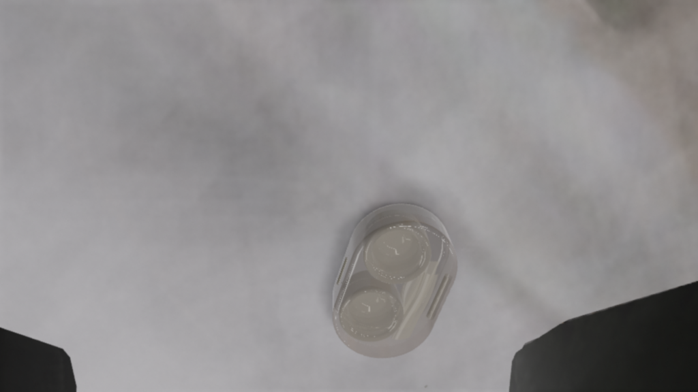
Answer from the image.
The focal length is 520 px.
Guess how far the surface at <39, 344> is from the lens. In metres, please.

I'd say 0.079 metres.

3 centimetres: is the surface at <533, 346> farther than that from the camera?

yes

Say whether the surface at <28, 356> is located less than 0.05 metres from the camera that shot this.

no

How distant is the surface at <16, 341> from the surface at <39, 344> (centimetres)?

About 0.6 centimetres apart.

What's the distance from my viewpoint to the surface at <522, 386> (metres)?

About 0.082 metres from the camera.

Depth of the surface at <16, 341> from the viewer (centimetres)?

7.4 centimetres from the camera.

